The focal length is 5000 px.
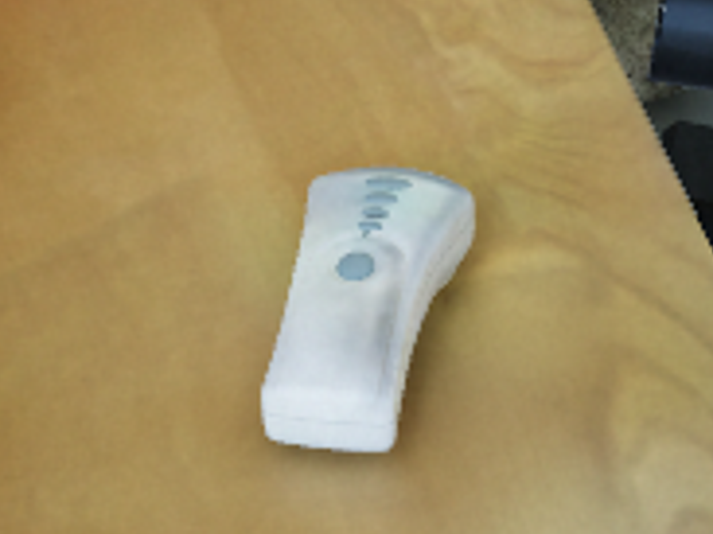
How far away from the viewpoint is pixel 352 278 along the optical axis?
1.774 m

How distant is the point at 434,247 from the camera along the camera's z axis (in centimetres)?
179.0

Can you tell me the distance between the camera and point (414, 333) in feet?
5.834

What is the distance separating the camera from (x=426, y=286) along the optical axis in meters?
1.786

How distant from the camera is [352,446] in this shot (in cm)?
175.0
